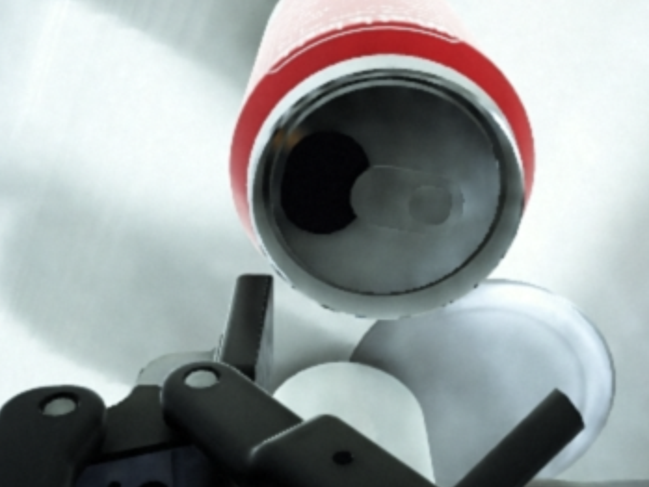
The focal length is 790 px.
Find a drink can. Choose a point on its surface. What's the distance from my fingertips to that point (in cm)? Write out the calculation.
Where the fingertips would meet: pixel (469, 288), depth ≈ 17.1 cm
Drink can: pixel (326, 134), depth ≈ 15.5 cm
Forward = object depth - fingertip depth = 15.5 - 17.1 = -1.6 cm
Right of the fingertips ≈ -3.1 cm
Down from the fingertips ≈ -3.3 cm
Straight-line distance = sqrt(forward^2 + right^2 + down^2) = sqrt((-1.6)^2 + (-3.1)^2 + (-3.3)^2) = 4.8 cm
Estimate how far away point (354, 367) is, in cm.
30.5
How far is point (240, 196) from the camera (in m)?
0.166
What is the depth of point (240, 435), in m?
0.099
